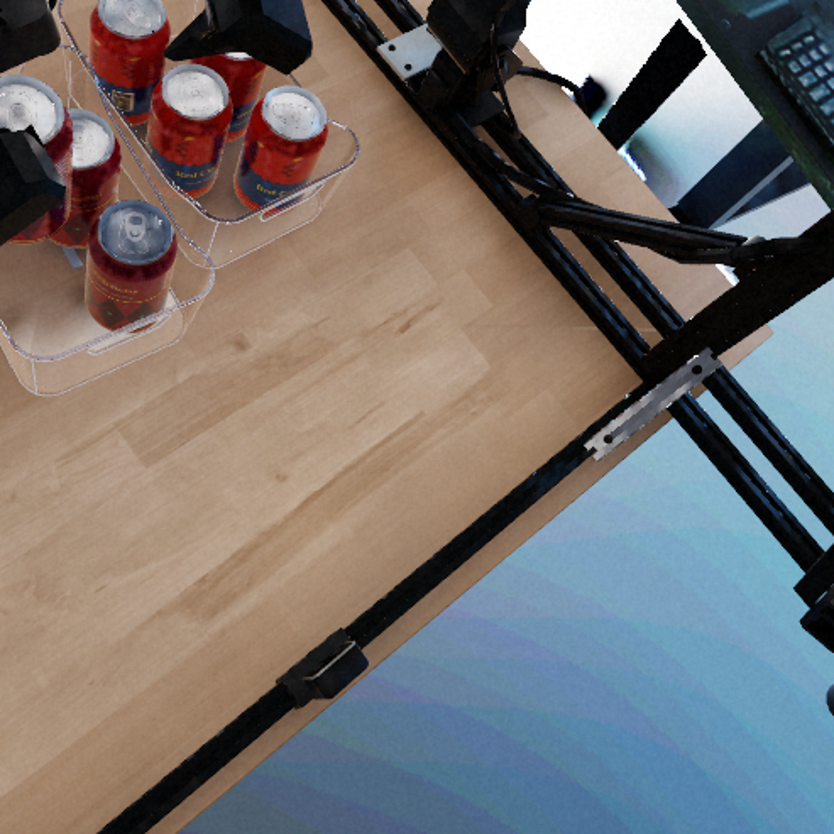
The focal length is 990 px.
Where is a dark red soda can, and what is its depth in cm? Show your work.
Position in the image: (122, 264)
Endpoints: (86, 263), (174, 268)
Size in pixels = √((174 − 86)² + (268 − 263)²) = 88 px
True size ≈ 6.5 cm
Depth = focal length × true size ÷ size in pixels = 990 × 6.5 ÷ 88 = 73.1 cm
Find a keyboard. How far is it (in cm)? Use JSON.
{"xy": [823, 102], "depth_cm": 112.9}
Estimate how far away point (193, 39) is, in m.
0.638
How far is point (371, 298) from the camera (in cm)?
91.0
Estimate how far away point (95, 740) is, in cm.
69.8
